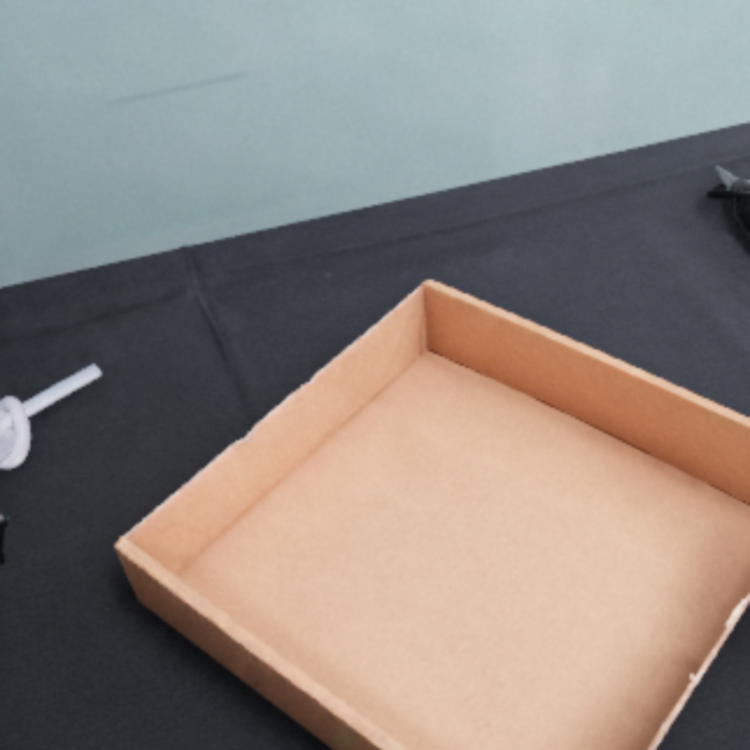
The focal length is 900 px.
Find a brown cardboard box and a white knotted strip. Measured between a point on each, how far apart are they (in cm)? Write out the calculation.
Brown cardboard box: pixel (506, 557), depth ≈ 37.7 cm
White knotted strip: pixel (1, 455), depth ≈ 39.8 cm
Gap in the image plane ≈ 22.6 cm
Depth gap = 39.8 - 37.7 = 2.1 cm
Total distance = √(gap in the image plane² + depth gap²) = √(22.6² + 2.1²) = 22.7 cm
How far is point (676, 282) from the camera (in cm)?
49.3
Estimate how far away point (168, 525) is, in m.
0.360
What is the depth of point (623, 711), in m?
0.332
